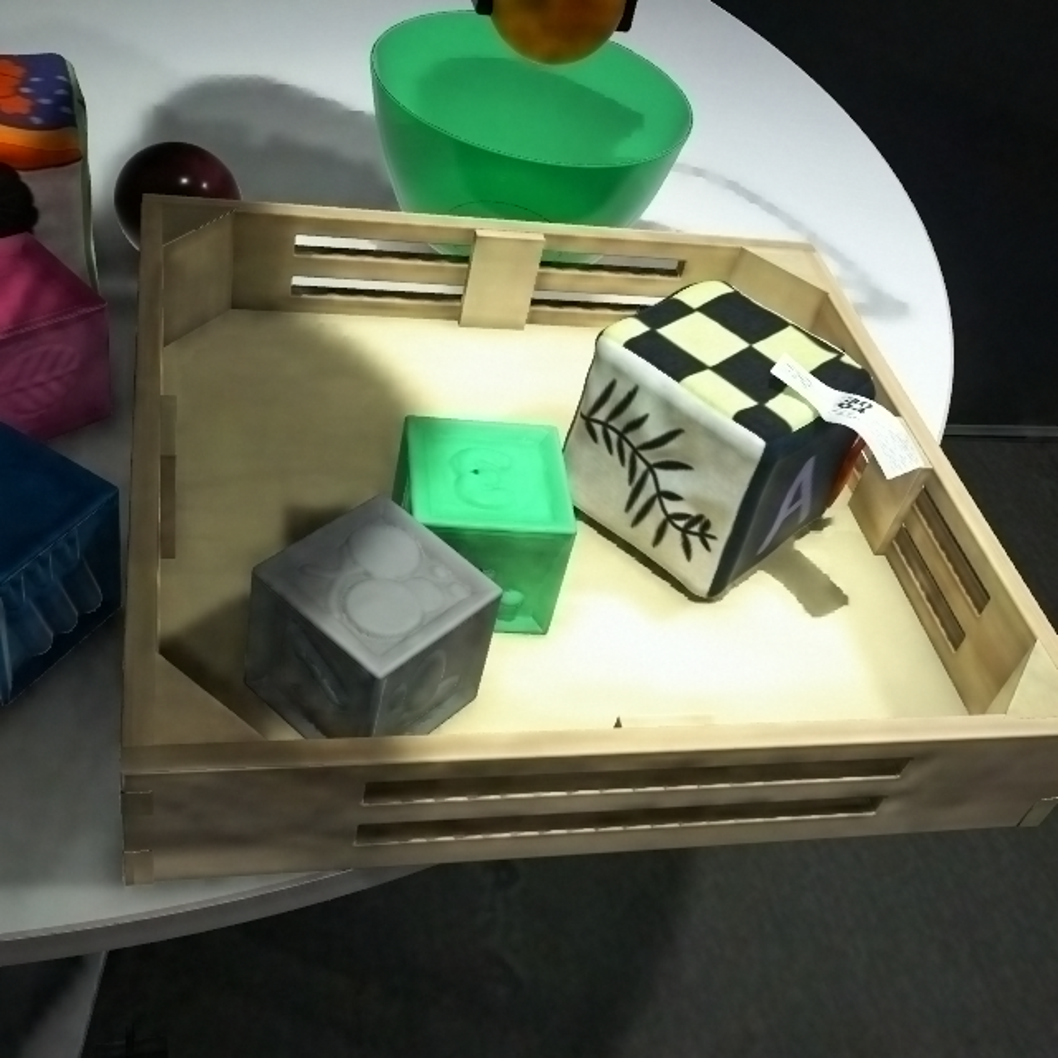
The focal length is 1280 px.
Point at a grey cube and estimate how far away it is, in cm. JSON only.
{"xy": [366, 662], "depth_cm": 35.8}
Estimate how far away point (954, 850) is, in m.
1.367
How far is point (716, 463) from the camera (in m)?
0.441
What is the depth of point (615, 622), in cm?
46.3
